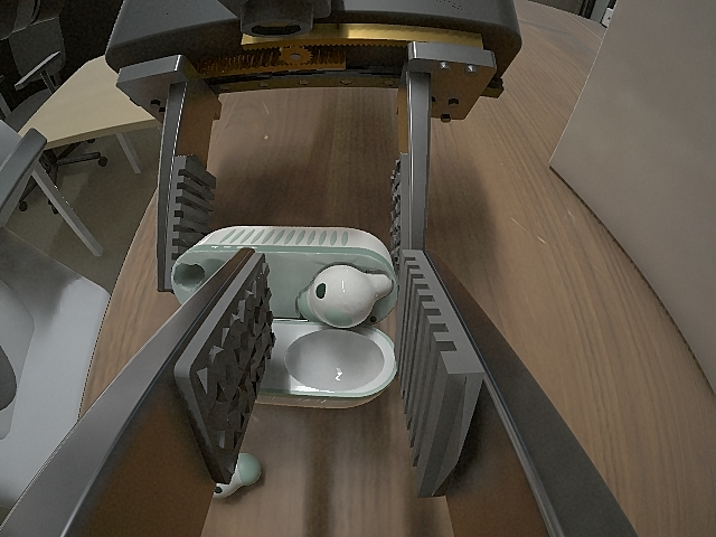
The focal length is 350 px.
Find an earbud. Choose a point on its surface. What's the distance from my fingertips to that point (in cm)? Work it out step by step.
Where the fingertips would meet: pixel (337, 303), depth: about 7.3 cm
Earbud: pixel (348, 300), depth: about 7.6 cm
Ahead = object depth - fingertip depth = 7.6 - 7.3 = 0.3 cm
Right of the fingertips: about 0.2 cm
Down from the fingertips: about 0.0 cm
Straight-line distance = sqrt(ahead^2 + right^2 + down^2) = sqrt(0.3^2 + 0.2^2 + 0.0^2) = 0.4 cm
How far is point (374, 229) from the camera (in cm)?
17.4
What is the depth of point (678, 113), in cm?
10.7
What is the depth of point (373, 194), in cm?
18.7
